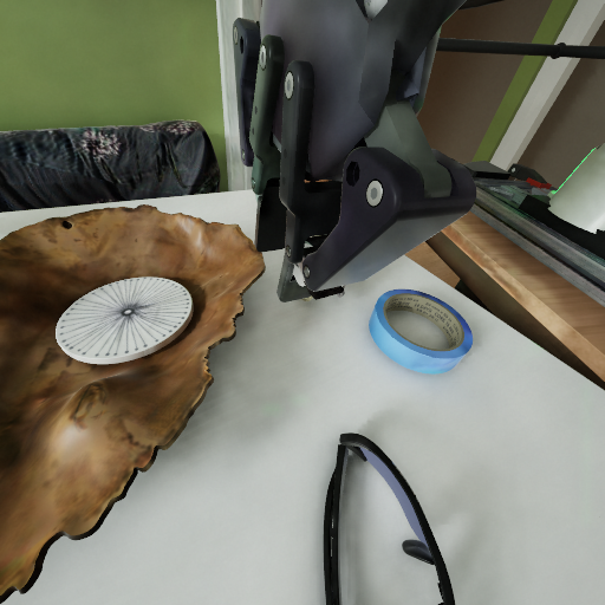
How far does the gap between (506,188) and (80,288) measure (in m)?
0.745

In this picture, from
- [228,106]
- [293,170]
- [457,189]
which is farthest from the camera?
[228,106]

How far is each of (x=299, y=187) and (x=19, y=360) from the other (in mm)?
240

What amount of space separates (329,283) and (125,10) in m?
1.009

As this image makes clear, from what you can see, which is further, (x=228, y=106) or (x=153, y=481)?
(x=228, y=106)

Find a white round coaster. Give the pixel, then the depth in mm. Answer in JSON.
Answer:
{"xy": [166, 310], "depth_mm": 236}

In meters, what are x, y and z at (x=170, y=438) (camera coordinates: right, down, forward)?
(-0.069, 0.071, 0.138)

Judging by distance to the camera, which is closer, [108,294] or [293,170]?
[293,170]

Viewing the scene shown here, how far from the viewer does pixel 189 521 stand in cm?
15.1

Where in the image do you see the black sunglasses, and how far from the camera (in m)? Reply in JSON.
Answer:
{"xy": [332, 538], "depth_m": 0.144}

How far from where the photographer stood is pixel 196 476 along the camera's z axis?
16.8 centimetres

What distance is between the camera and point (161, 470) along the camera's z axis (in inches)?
6.60

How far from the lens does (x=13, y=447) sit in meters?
0.148

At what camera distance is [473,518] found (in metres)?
0.170

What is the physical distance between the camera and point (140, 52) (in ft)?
2.327

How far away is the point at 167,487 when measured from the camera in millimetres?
162

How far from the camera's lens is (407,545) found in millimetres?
143

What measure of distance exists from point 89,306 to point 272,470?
207mm

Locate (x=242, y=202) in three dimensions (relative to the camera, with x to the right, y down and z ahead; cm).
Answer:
(-10.9, -18.2, 48.2)
